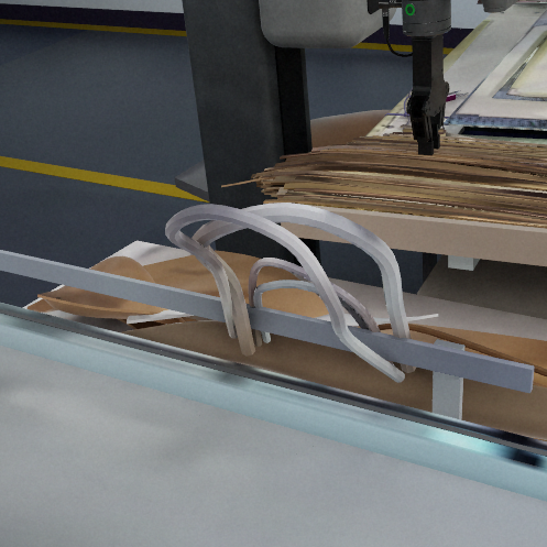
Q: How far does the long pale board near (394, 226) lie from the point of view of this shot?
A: 1106 mm.
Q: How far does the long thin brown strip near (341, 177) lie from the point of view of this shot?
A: 1229 mm.
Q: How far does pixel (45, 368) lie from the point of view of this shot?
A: 926 mm.
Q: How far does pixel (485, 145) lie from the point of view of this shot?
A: 1300 mm.
